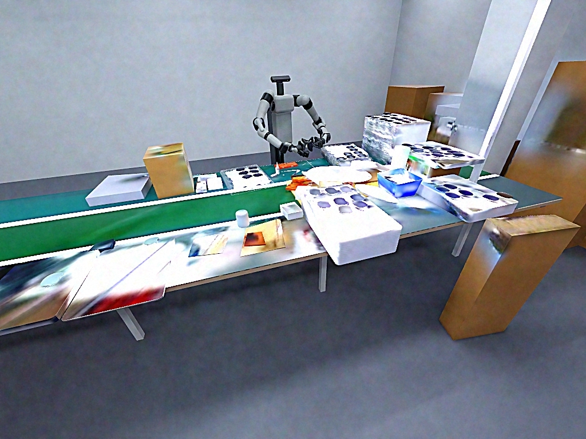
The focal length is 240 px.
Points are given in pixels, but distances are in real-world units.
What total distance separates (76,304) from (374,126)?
2246 mm

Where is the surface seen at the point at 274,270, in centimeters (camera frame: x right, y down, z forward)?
(-16.0, 45.1, 209.9)

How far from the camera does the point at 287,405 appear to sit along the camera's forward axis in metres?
1.244

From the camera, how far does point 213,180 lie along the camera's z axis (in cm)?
182.1

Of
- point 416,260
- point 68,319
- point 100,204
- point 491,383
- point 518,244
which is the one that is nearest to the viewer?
point 68,319

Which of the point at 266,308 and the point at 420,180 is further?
the point at 266,308

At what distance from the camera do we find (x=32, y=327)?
804mm

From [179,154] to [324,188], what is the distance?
3.171 ft

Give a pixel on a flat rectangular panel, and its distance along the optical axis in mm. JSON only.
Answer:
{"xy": [123, 288], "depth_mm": 932}

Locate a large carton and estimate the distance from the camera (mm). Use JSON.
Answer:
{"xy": [169, 164], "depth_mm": 1540}

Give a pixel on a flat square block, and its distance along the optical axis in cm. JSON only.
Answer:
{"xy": [126, 183], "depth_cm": 172.2}

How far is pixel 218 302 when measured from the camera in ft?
5.990

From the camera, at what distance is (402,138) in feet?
6.131

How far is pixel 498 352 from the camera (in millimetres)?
1430

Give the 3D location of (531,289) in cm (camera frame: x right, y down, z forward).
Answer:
(134.6, 39.5, 132.9)

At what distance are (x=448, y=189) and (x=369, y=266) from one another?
93.5 cm

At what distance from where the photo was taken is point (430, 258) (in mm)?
2151

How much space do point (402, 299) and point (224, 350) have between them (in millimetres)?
1317

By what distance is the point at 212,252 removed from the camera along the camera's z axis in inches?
43.61

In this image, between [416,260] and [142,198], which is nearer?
[142,198]
